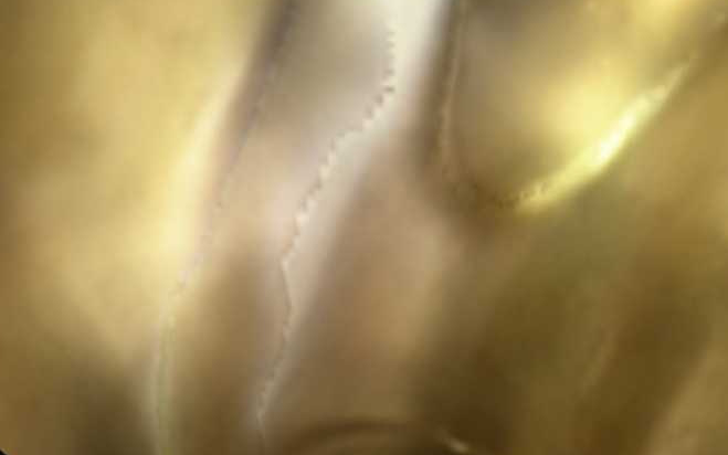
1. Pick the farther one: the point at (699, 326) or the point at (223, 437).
The point at (223, 437).
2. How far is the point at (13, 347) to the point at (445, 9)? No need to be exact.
~2 inches.
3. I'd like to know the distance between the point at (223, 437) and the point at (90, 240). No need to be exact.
~1 inch.
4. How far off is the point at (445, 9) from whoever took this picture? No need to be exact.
~4 inches.
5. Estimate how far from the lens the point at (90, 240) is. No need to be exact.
~4 inches.
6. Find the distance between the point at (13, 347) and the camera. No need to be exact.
~3 inches.
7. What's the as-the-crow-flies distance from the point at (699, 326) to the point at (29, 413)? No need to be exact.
~2 inches.
